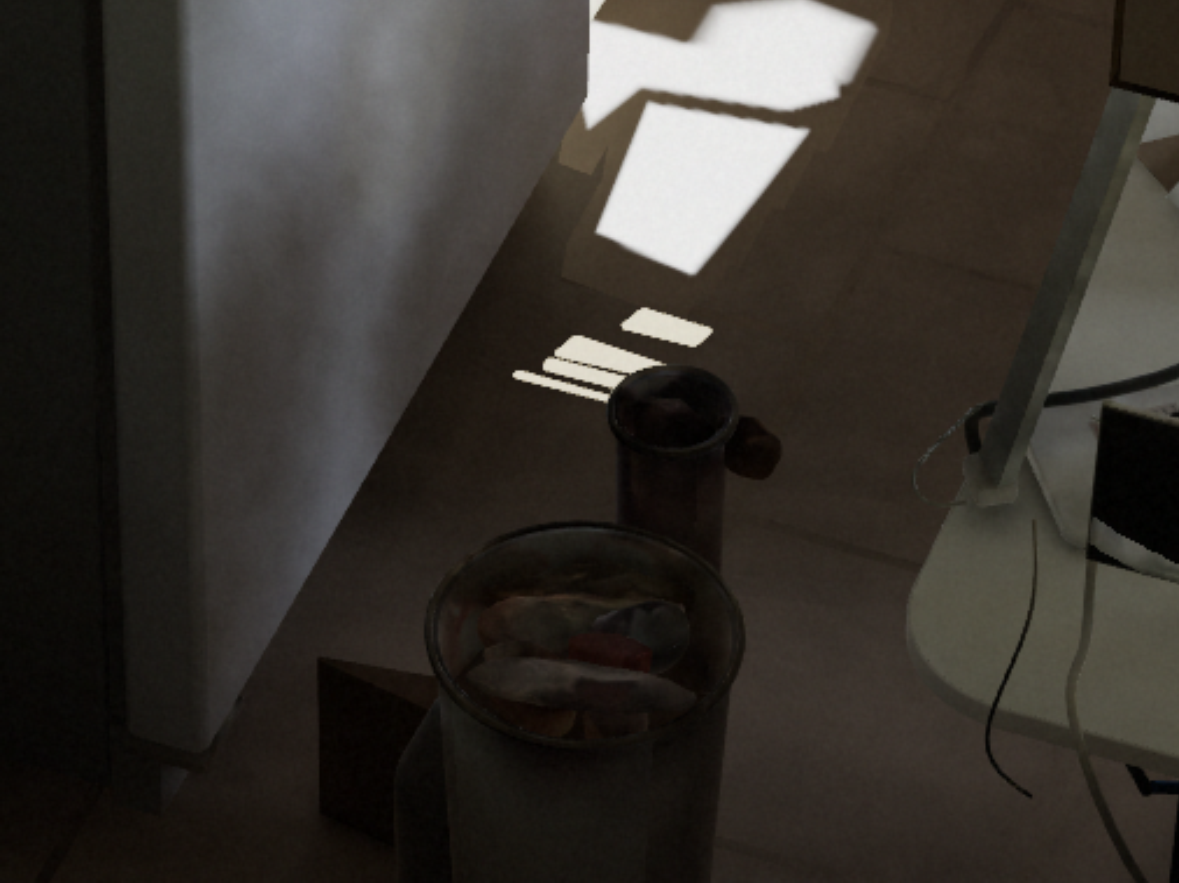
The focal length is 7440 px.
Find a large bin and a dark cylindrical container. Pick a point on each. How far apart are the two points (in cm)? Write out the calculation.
Large bin: at (532, 618), depth ≈ 465.9 cm
Dark cylindrical container: at (669, 453), depth ≈ 471.6 cm
Gap in the image plane ≈ 13.0 cm
Depth gap = 471.6 − 465.9 = 5.7 cm
Straight-line distance = √(gap in the image plane² + depth gap²) = √(13.0² + 5.7²) = 14.2 cm
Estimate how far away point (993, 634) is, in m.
4.226
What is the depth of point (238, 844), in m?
5.086
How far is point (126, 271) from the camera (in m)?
4.762
